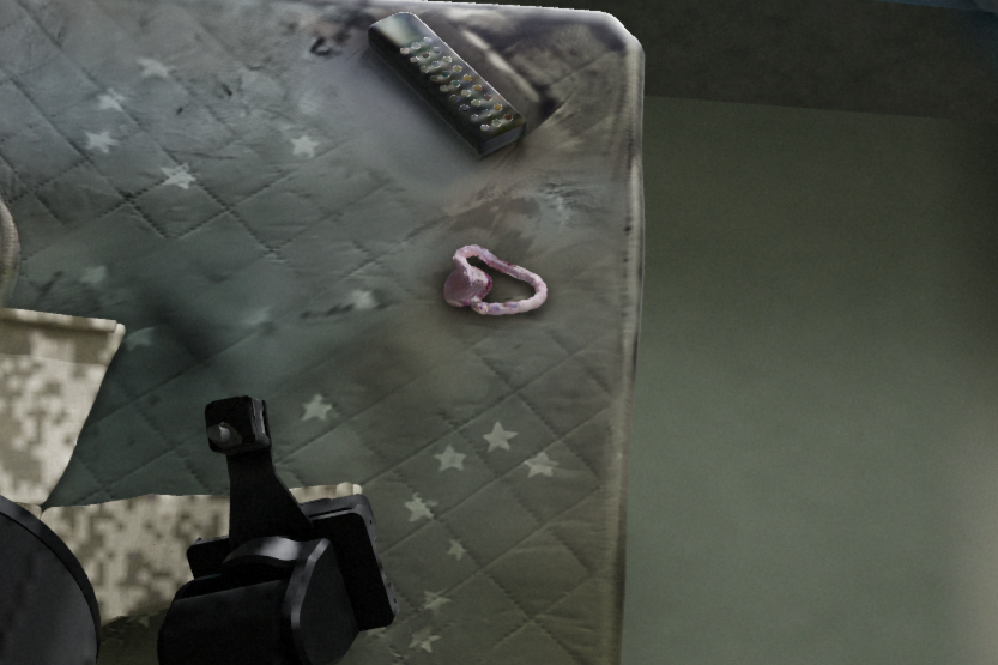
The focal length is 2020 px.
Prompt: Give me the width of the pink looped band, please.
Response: Maybe 0.07 m.

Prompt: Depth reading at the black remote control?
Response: Around 1.52 m.

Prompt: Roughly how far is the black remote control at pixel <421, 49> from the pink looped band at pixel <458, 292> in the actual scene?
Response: I'd say 0.24 m.

